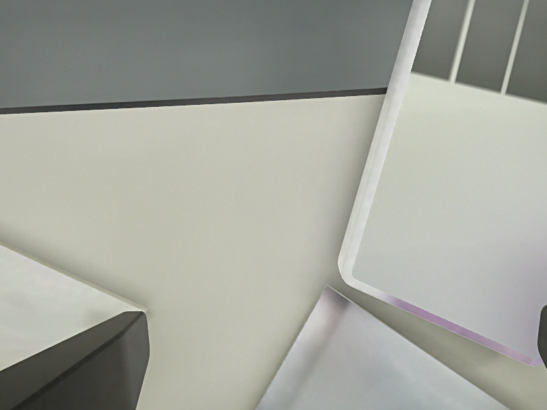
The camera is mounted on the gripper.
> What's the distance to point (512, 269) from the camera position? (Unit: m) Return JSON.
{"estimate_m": 0.152}
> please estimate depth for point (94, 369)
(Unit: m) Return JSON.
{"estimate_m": 0.084}
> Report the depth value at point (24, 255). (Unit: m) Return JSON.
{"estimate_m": 0.177}
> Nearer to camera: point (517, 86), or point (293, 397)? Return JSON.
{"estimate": "point (517, 86)"}
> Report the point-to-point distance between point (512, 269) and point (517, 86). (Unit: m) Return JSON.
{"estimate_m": 0.052}
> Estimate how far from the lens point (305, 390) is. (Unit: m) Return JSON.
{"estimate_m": 0.172}
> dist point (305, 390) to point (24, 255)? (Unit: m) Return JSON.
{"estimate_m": 0.102}
